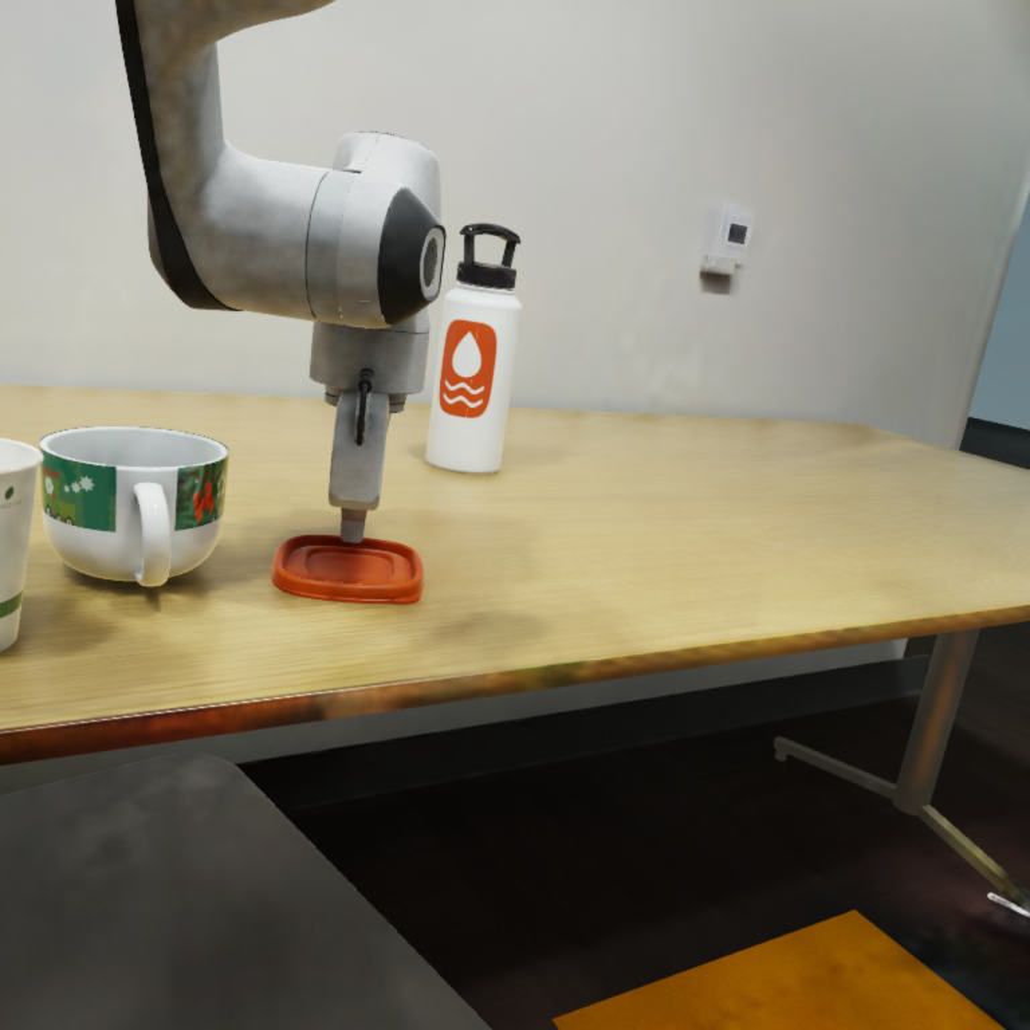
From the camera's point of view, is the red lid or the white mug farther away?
the red lid
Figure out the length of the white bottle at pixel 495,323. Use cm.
21.4 centimetres or so.
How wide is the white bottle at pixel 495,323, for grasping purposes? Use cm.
Close to 8.9 centimetres.
